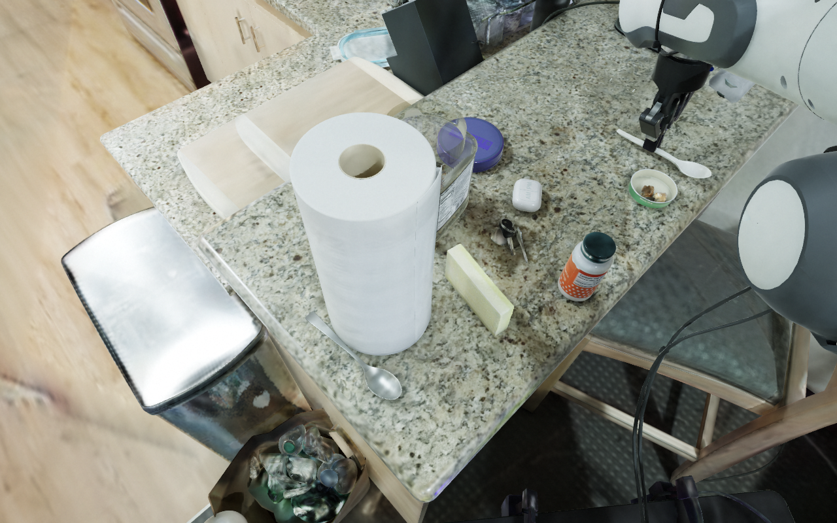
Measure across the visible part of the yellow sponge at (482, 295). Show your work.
Actual span ≈ 12.3 cm
Edge pixels: (447, 252), (507, 325)
Apparent span = √((507 − 447)² + (325 − 252)²) = 94 px
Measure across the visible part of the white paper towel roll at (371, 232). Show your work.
Actual span ≈ 12.7 cm
Edge pixels: (311, 250), (438, 214)
Apparent span = √((438 − 311)² + (250 − 214)²) = 132 px
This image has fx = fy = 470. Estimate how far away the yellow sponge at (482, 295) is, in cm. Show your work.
Depth = focal length × actual span ÷ apparent span = 470 × 12.3 ÷ 94 = 61.5 cm
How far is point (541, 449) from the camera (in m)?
1.479
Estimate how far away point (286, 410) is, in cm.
128.4
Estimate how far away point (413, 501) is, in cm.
86.5
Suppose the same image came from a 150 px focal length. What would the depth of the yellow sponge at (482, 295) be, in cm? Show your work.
Depth = focal length × actual span ÷ apparent span = 150 × 12.3 ÷ 94 = 19.6 cm
